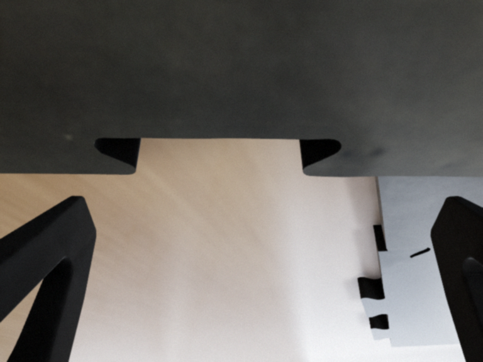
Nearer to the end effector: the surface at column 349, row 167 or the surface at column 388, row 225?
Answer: the surface at column 349, row 167
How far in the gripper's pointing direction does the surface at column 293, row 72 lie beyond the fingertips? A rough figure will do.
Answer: 0.01 meters
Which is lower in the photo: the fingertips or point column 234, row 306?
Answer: point column 234, row 306
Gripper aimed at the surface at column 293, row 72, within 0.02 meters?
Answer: no
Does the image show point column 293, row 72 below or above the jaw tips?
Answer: above
